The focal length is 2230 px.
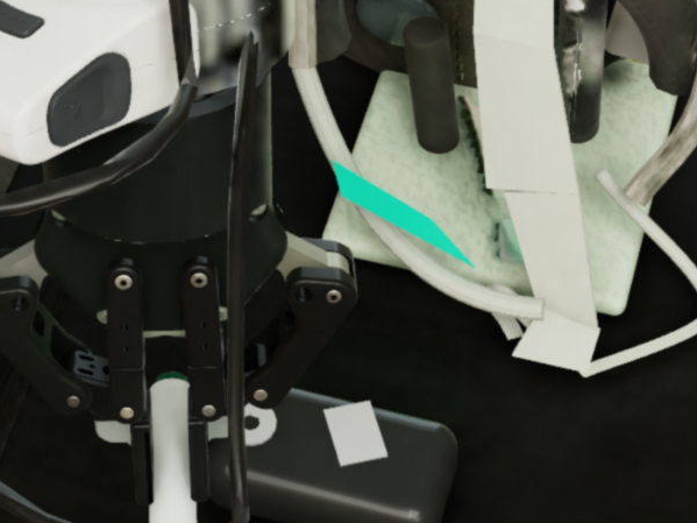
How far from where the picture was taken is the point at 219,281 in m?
0.747

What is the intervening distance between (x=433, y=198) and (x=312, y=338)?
277mm

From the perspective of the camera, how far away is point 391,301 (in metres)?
1.005

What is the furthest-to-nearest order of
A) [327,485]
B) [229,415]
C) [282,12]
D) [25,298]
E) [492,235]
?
[492,235]
[327,485]
[25,298]
[282,12]
[229,415]

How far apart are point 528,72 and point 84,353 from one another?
23.7 cm

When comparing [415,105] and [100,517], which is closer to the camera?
[100,517]

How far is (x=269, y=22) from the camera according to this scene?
0.680 meters

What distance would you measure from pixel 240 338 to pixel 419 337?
37.5 centimetres

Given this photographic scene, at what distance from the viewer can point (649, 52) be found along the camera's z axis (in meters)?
0.948

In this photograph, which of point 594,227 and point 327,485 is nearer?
point 327,485

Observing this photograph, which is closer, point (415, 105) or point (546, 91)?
point (546, 91)

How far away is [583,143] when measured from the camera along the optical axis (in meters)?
1.047

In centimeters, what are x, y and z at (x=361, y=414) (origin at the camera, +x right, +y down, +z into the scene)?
(0.5, 6.3, 92.5)

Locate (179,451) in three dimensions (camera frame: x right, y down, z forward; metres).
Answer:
(-0.061, 0.069, 0.806)

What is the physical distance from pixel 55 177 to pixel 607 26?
375 mm

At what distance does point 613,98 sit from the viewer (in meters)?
1.064

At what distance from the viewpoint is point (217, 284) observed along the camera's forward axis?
741mm

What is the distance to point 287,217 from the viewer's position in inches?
40.66

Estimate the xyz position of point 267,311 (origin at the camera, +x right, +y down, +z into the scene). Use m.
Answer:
(-0.036, 0.022, 0.999)

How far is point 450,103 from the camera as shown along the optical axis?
1.021 metres

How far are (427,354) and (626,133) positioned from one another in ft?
0.501

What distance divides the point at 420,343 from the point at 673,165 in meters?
0.136

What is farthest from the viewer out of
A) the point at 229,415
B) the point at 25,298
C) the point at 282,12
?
the point at 25,298
